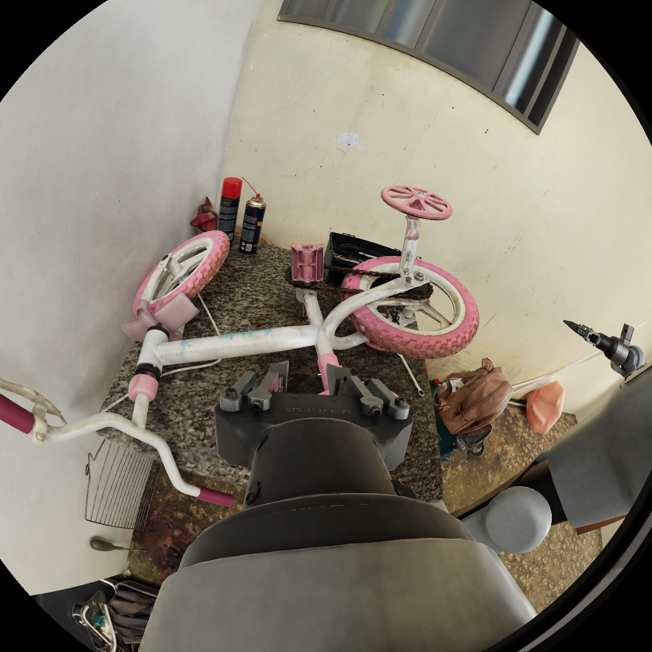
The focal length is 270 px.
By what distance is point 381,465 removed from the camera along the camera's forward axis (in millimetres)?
74

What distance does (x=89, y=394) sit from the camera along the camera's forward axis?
0.421 m

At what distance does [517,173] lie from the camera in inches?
28.53

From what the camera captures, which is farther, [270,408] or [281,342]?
[281,342]

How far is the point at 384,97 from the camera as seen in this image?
63.0 centimetres

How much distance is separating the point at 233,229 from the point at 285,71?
56.3 cm

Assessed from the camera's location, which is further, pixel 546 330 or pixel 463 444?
pixel 546 330

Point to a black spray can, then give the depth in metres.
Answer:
[252,236], 0.687 metres

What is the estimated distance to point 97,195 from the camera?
30.9 centimetres

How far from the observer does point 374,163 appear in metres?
0.806

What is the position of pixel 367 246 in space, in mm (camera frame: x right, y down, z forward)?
(131, -253, 827)

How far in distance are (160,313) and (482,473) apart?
5.941 feet

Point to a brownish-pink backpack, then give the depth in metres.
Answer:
[475,403], 0.910 metres

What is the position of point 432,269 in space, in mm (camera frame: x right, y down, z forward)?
(235, -126, 557)

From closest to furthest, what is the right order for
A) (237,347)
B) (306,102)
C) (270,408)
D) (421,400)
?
1. (270,408)
2. (237,347)
3. (421,400)
4. (306,102)

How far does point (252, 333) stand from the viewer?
401 mm

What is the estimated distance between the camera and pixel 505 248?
96.2cm

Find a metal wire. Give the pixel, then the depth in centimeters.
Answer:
[98,450], 42.6 centimeters

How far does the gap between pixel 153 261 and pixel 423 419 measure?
2.582 feet

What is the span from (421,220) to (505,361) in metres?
1.155
